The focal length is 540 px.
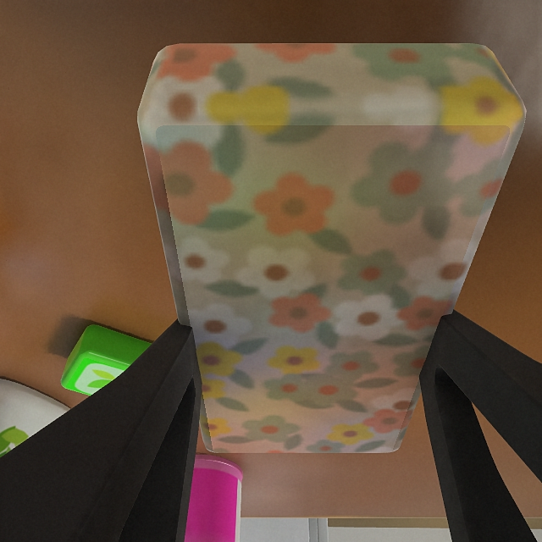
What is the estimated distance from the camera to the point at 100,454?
0.06 m

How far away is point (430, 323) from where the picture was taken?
10.4 cm

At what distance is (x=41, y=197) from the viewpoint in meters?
0.26

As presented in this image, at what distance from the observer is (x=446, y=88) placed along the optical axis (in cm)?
7.3

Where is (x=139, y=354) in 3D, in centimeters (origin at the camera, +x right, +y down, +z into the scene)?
(-8.0, 5.1, 33.1)

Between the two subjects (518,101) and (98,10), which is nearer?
(518,101)

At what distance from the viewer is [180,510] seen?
0.10m

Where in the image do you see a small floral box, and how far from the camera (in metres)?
(284, 266), 0.093 metres

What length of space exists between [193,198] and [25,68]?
0.17 metres

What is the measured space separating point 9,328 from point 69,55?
7.59 inches

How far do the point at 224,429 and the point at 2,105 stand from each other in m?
0.17

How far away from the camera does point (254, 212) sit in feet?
0.28

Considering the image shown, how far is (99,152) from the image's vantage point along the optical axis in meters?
0.24

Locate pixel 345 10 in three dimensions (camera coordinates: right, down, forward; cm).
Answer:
(2.7, -9.3, 19.3)

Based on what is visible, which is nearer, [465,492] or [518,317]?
[465,492]

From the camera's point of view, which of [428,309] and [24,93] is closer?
[428,309]

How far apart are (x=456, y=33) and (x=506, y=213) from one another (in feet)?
0.32

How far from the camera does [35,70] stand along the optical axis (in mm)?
211
